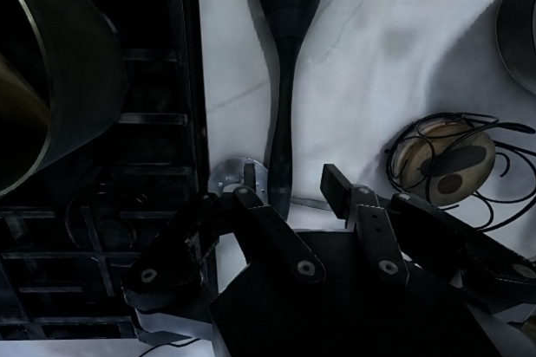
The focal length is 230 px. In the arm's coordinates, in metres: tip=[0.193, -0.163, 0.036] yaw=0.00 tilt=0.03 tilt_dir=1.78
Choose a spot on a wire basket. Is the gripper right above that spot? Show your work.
Wire basket: pixel (428, 174)
Where the gripper would land: (269, 134)
Offset right in the picture ≈ 0.142 m
Offset up in the picture ≈ -0.017 m
Picture right, in the arm's axes = (cos(yaw), sin(yaw)) = (cos(0.00), sin(0.00)) = (1.000, 0.000)
Picture up, in the arm's axes = (-sin(yaw), cos(yaw)) = (0.000, 1.000)
Move = offset right × picture right + offset up × picture up = 0.142 × (1.000, 0.000) + (-0.017) × (0.000, 1.000) = (0.142, -0.017) m
Goal = tip + move = (0.193, -0.163) + (0.142, -0.017) = (0.335, -0.180) m
Distance to move = √(0.142² + (-0.017)²) = 0.143 m
Lined up (within 0.02 m)? 0.143 ≥ 0.02, so no
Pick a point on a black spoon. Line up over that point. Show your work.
Black spoon: pixel (294, 16)
Where the gripper would land: (269, 134)
Offset right in the picture ≈ 0.013 m
Offset up in the picture ≈ 0.117 m
Picture right, in the arm's axes = (cos(yaw), sin(yaw)) = (cos(0.00), sin(0.00)) = (1.000, 0.000)
Picture up, in the arm's axes = (-sin(yaw), cos(yaw)) = (0.000, 1.000)
Move = offset right × picture right + offset up × picture up = 0.013 × (1.000, 0.000) + 0.117 × (0.000, 1.000) = (0.013, 0.117) m
Goal = tip + move = (0.193, -0.163) + (0.013, 0.117) = (0.206, -0.046) m
Distance to move = √(0.013² + 0.117²) = 0.118 m
Lined up to begin with (within 0.02 m)? 0.118 ≥ 0.02, so no
